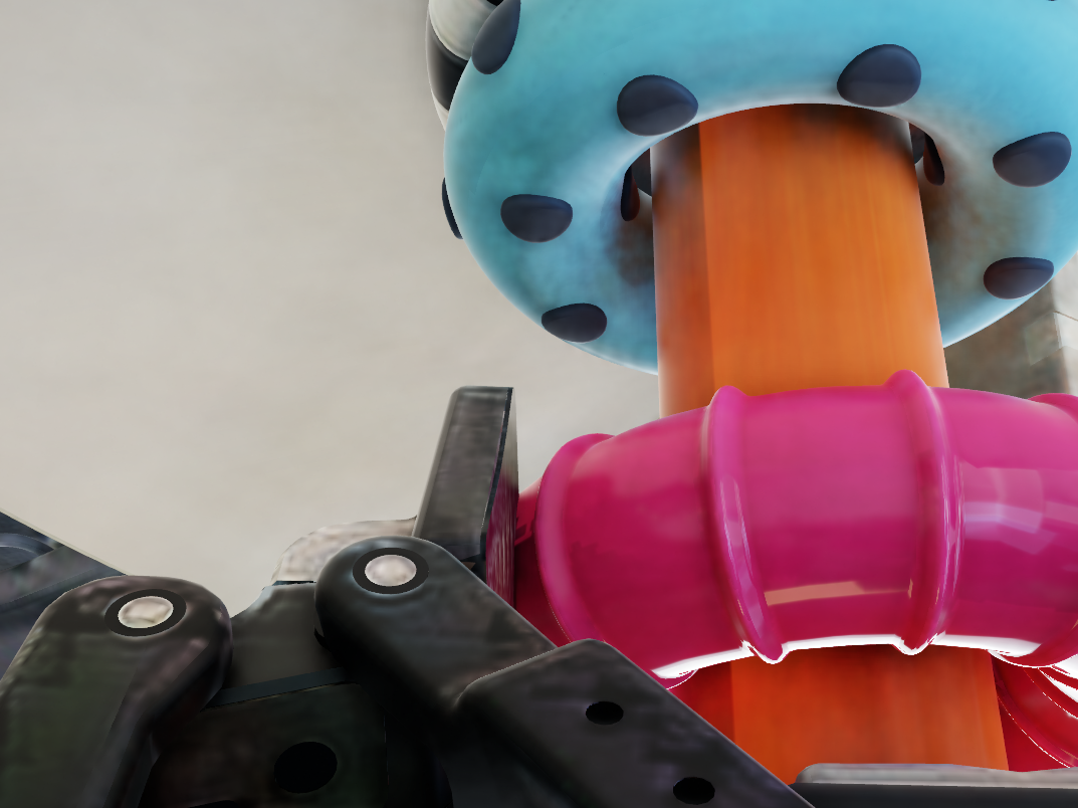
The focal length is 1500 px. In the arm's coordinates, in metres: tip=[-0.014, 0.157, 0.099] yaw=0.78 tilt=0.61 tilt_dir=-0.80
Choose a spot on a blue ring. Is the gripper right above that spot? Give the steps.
Blue ring: at (1016, 168)
Spot straight below the gripper: (822, 3)
Gap right in the picture ~ 0.023 m
Gap up in the picture ~ -0.001 m
Picture right, in the arm's axes = (cos(yaw), sin(yaw)) = (cos(0.78), sin(0.78)) = (0.711, 0.703)
Picture up, in the arm's axes = (-sin(yaw), cos(yaw)) = (-0.703, 0.711)
Move = gap right * picture right + gap up * picture up = 0.023 * (0.711, 0.703) + (-0.001) * (-0.703, 0.711) = (0.017, 0.015) m
Target = tip + move = (-0.014, 0.157) + (0.017, 0.015) = (0.003, 0.172) m
Length of the move = sqrt(0.017**2 + 0.015**2) = 0.023 m
Lined up (within 0.02 m)? 0.023 >= 0.02, so no
